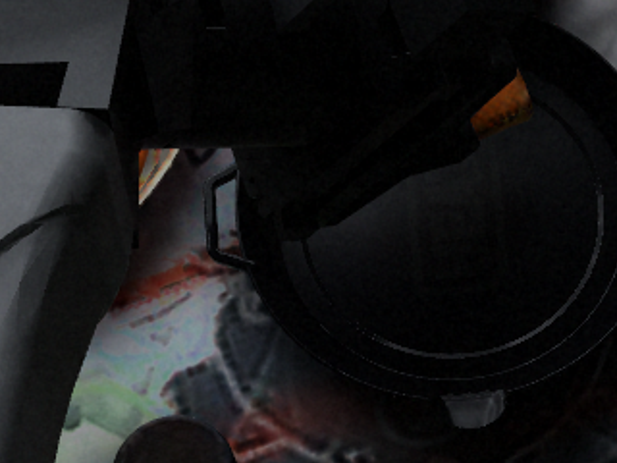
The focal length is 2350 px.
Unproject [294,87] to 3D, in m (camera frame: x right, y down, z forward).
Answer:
(-0.004, -0.041, 0.675)

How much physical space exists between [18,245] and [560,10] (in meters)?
0.39

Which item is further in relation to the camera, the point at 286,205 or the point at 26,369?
the point at 286,205

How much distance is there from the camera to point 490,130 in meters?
0.80

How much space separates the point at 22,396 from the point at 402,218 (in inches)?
13.82

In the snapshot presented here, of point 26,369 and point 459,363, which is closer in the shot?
point 26,369

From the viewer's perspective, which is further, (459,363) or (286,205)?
(459,363)

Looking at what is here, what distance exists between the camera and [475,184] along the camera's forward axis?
2.775ft

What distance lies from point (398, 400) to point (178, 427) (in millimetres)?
77

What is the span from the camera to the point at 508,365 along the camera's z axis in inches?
32.25

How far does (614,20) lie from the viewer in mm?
870

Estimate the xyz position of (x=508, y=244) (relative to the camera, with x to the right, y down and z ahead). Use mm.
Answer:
(71, 4, 837)

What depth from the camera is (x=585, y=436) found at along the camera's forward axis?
0.81 meters

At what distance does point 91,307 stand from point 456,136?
0.795ft

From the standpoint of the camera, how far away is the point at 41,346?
1.708 ft

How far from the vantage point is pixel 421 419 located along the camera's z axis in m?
0.82

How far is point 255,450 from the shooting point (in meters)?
0.82
